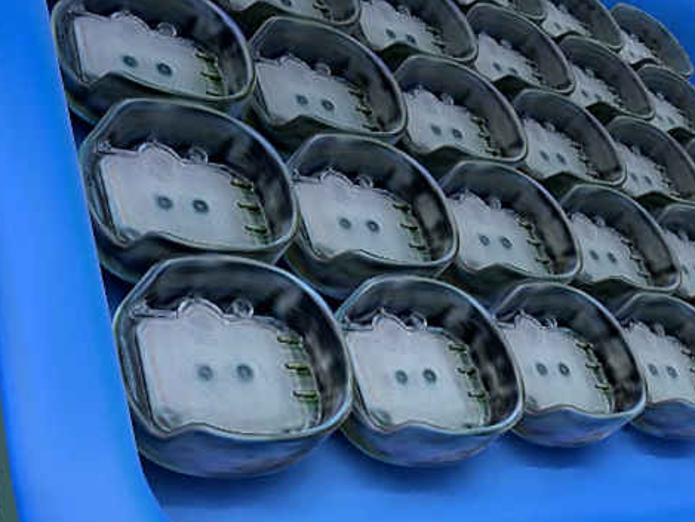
[request] Need depth of the spot at column 122, row 8 from the camera. Measure in m. A rough figure will do.
[reply] 0.14 metres
[request] Which is the closer of the two, the spot at column 329, row 94 or the housing at column 231, row 378?
[reply] the housing at column 231, row 378
[request] Which is at a greater distance from the camera, the spot at column 157, row 76 or the spot at column 42, row 98?
[reply] the spot at column 157, row 76
[request] How far is the spot at column 108, row 484 from me, looking through this camera (m)? A rough figure will do.
[reply] 0.07 metres
